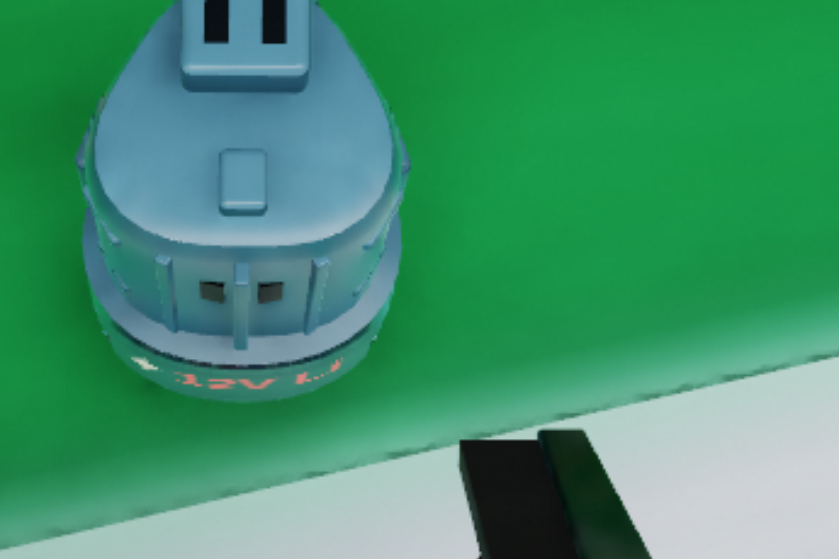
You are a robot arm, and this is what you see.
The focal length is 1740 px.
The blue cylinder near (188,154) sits 4.4 centimeters from the gripper's fingertips.
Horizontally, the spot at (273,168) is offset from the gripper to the right.
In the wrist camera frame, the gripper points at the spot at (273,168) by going up.
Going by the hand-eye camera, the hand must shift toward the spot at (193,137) up.
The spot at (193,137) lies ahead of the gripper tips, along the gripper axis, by 3.8 centimeters.
